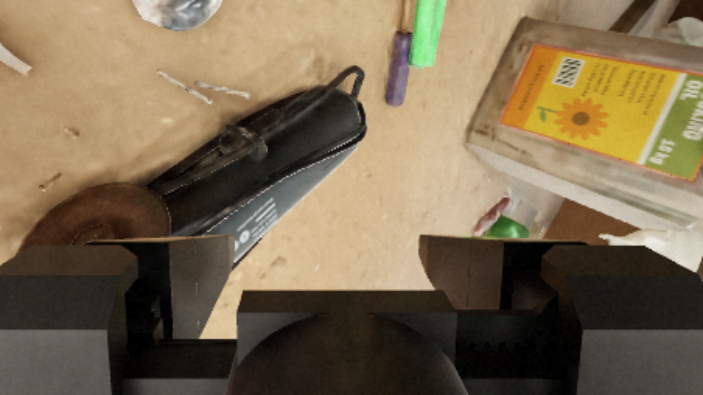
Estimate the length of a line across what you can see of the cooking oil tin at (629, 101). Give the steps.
Physical span ≈ 27.6 cm
Opposite edges: (586, 206), (655, 39)
Span in pixels = sqrt((655 - 586)^2 + (206 - 39)^2) = 181 px
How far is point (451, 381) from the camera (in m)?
0.086
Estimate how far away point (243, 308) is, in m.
0.098
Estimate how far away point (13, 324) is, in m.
0.102
